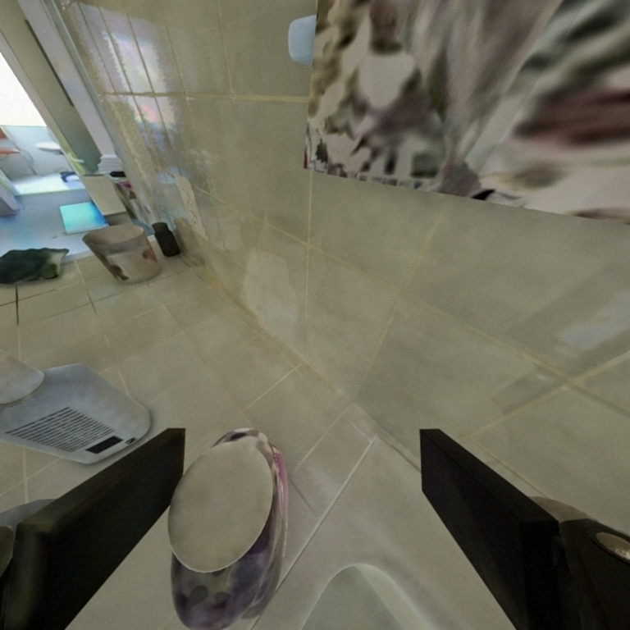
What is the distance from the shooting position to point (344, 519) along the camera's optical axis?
23.4 cm

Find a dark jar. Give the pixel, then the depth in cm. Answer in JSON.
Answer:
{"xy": [160, 234], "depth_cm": 57.6}

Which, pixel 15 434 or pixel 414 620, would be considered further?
pixel 414 620

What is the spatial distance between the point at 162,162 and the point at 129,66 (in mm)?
125

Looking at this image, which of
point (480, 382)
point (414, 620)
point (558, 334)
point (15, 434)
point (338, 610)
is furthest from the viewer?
point (338, 610)

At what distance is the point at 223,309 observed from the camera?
1.548ft

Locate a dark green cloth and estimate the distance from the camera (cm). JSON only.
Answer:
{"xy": [37, 268], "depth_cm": 50.5}

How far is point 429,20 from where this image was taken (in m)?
0.07

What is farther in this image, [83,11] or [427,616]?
[83,11]

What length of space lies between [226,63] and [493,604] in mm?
576

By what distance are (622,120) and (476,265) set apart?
8.1 cm

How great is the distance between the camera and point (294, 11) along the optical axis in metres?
0.13

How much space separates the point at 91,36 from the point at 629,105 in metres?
0.73

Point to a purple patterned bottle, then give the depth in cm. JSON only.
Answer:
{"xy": [213, 532], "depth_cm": 5.8}

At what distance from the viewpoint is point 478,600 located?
0.20 meters

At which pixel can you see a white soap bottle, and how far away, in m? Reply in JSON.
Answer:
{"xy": [89, 403], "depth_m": 0.207}

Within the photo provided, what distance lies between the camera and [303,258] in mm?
241

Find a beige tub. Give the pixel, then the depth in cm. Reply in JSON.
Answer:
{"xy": [118, 244], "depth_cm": 45.3}

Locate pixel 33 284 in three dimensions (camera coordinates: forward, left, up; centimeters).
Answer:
(49.5, 69.3, 7.6)

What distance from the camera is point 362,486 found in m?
0.26

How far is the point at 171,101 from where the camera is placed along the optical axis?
0.28m

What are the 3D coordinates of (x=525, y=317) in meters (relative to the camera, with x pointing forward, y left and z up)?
(0.121, -0.127, -0.001)
